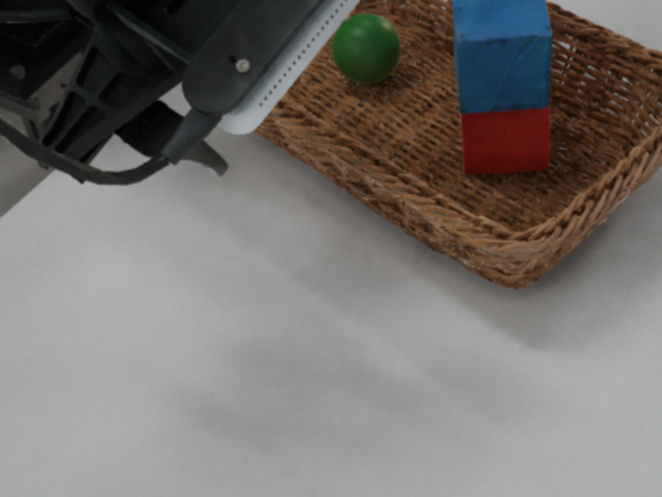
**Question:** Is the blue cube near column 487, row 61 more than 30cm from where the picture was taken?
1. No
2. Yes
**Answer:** 2. Yes

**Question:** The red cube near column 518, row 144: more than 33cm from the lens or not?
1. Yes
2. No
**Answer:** 1. Yes

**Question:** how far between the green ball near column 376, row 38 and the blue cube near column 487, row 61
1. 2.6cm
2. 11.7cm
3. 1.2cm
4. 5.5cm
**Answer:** 2. 11.7cm

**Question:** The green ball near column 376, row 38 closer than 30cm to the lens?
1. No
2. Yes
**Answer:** 1. No

